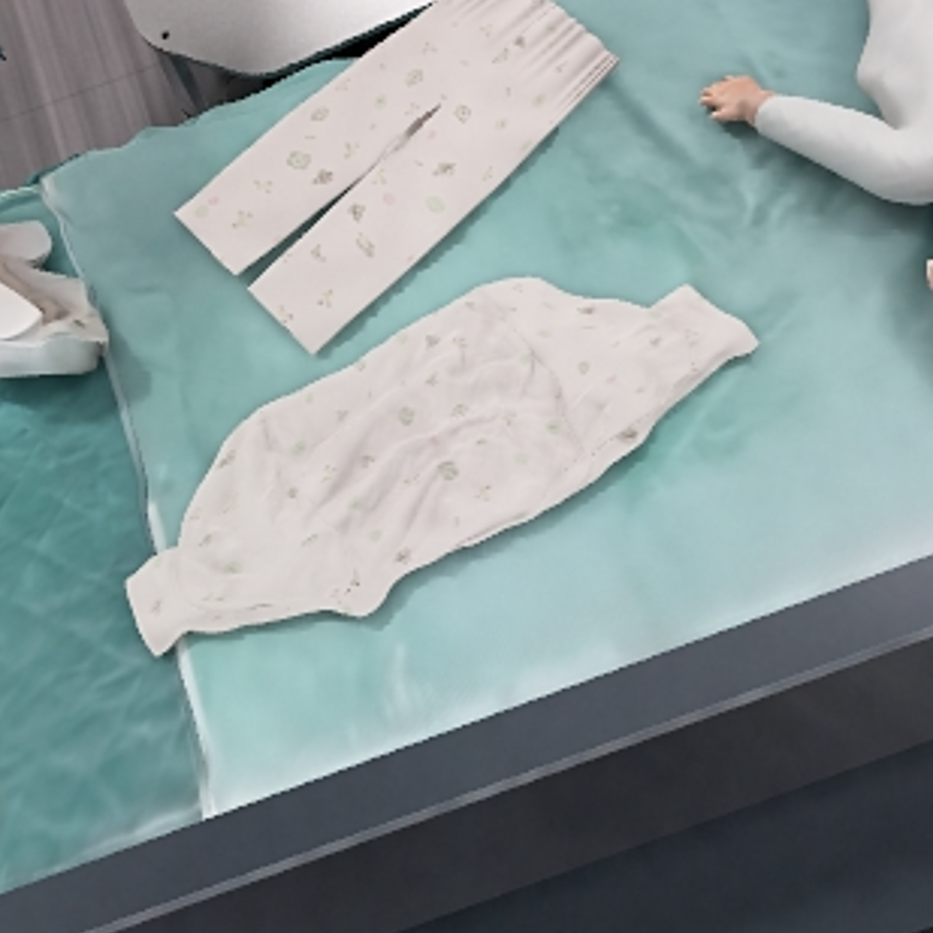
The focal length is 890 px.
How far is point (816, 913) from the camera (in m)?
0.279
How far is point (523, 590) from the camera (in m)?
0.723
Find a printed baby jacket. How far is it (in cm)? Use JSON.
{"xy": [436, 475], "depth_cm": 73.7}
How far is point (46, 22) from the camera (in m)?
1.638
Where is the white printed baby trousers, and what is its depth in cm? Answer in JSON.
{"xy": [481, 46], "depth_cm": 80.9}
